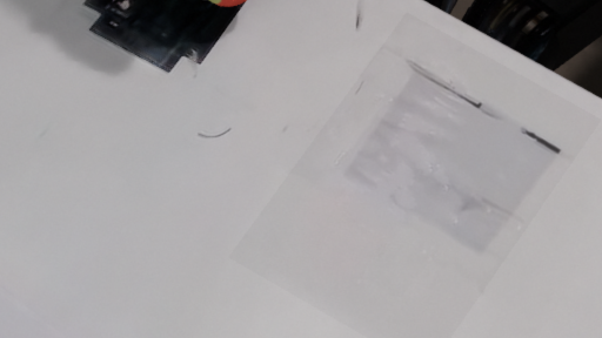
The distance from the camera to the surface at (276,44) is 4.41 metres.
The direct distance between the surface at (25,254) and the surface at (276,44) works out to 0.36 metres.
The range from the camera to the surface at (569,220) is 4.30 metres.
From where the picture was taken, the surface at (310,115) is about 4.37 metres away.
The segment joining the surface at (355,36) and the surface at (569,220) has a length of 0.31 metres.
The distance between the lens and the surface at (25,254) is 4.29 metres.
